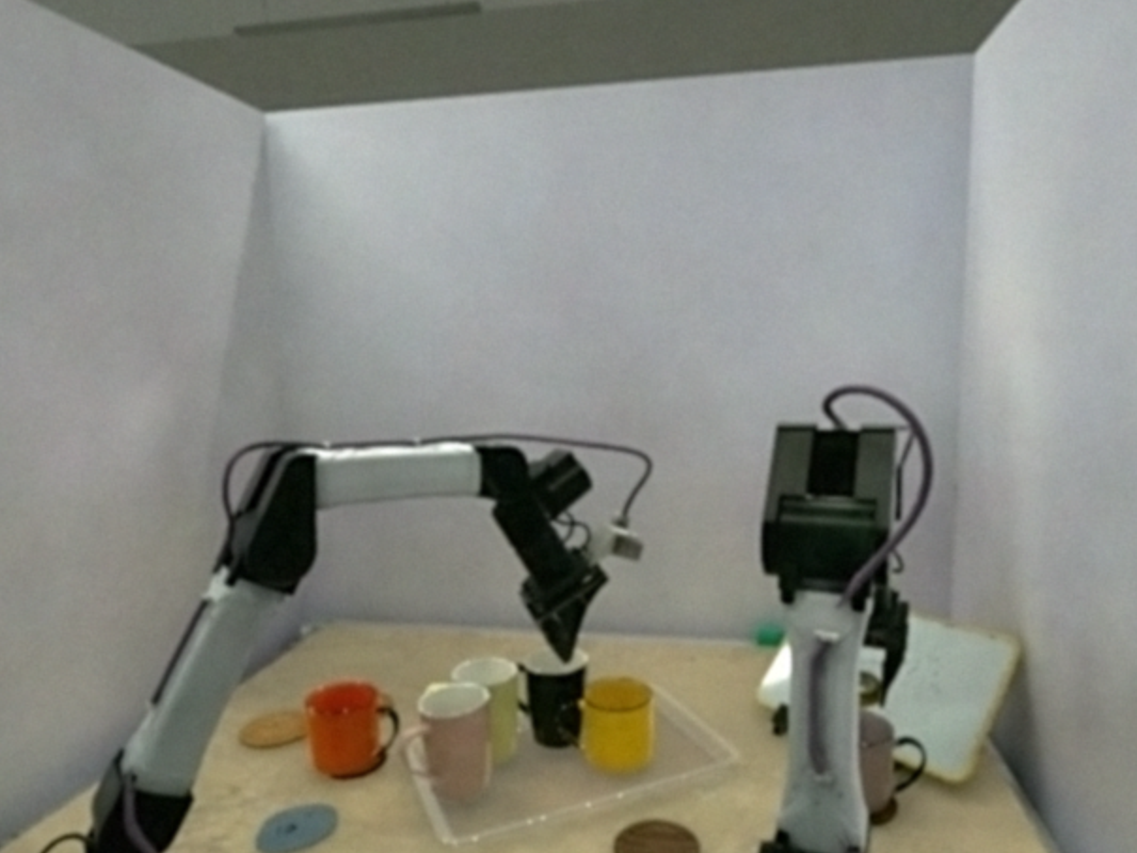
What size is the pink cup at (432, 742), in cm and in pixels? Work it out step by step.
True span ≈ 11.0 cm
Edge pixels: (397, 742), (491, 742)
Span in the image = 491 − 397 = 94 px
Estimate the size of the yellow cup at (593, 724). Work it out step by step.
True span ≈ 12.2 cm
Edge pixels: (557, 724), (653, 724)
Span in the image = 653 − 557 = 96 px
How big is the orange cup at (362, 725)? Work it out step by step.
True span ≈ 11.5 cm
Edge pixels: (307, 733), (400, 721)
Span in the image = √((400 − 307)² + (733 − 721)²) = 94 px
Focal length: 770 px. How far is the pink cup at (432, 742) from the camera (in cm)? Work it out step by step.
Distance from the camera = focal length × true span ÷ span in the image = 770 × 11.0 ÷ 94 = 90.1 cm
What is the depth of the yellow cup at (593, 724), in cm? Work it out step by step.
Distance from the camera = focal length × true span ÷ span in the image = 770 × 12.2 ÷ 96 = 97.9 cm
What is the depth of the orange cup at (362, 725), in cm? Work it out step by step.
Distance from the camera = focal length × true span ÷ span in the image = 770 × 11.5 ÷ 94 = 94.2 cm
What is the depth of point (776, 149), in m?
1.260
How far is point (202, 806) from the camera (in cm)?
91.3
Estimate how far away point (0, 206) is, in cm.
90.8
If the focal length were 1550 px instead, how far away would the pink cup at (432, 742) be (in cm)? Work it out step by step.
Distance from the camera = focal length × true span ÷ span in the image = 1550 × 11.0 ÷ 94 = 181.4 cm
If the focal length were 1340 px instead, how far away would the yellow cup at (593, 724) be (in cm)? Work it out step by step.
Distance from the camera = focal length × true span ÷ span in the image = 1340 × 12.2 ÷ 96 = 170.3 cm
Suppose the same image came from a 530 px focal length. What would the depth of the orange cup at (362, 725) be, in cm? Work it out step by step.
Distance from the camera = focal length × true span ÷ span in the image = 530 × 11.5 ÷ 94 = 64.8 cm
